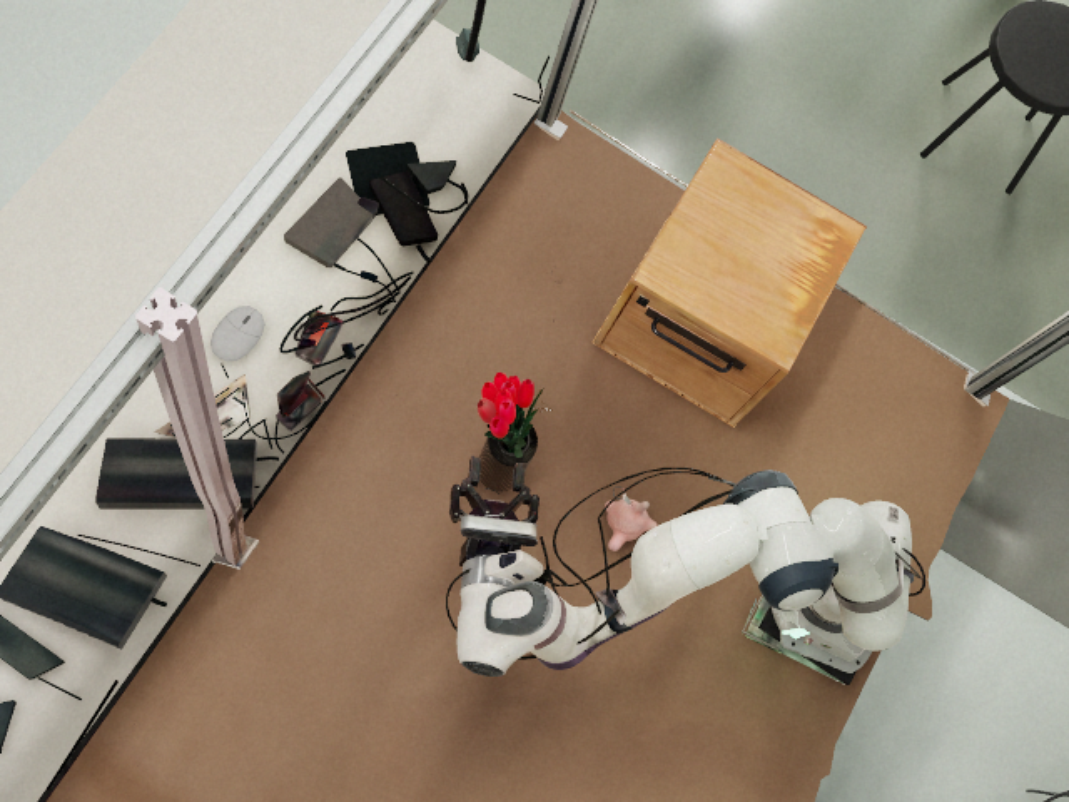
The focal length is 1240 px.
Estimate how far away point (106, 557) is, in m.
2.216
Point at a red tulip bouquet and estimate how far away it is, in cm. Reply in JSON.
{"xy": [495, 408], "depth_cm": 215.1}
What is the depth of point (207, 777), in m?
2.169
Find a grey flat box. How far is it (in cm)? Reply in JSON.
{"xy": [354, 213], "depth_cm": 253.1}
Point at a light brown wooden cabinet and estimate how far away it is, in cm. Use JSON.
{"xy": [769, 254], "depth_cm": 230.0}
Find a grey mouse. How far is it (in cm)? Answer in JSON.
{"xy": [249, 323], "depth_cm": 242.2}
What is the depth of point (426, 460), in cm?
241.7
